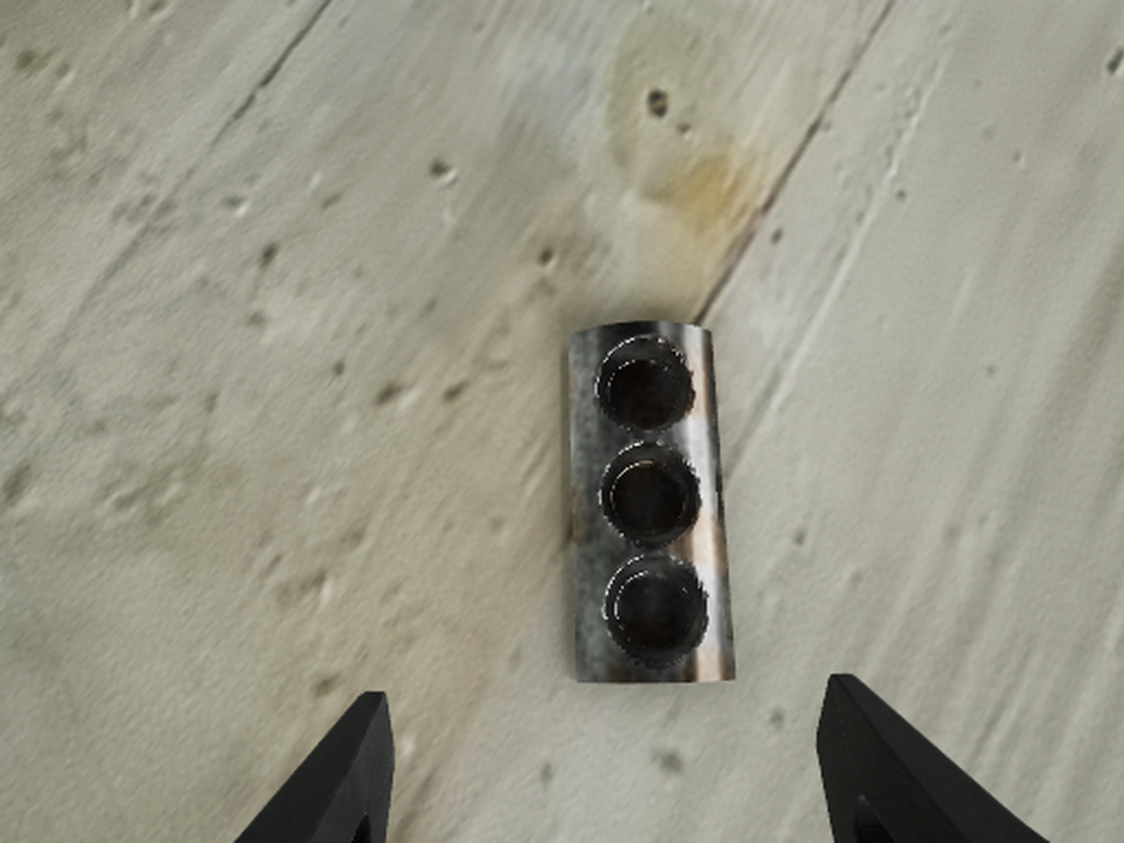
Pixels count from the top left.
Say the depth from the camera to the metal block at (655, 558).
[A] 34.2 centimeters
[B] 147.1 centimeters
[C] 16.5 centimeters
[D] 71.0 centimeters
[C]
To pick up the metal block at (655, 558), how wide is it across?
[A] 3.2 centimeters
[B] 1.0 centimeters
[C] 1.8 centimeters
[A]
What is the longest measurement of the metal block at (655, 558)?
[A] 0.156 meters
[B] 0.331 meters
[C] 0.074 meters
[C]
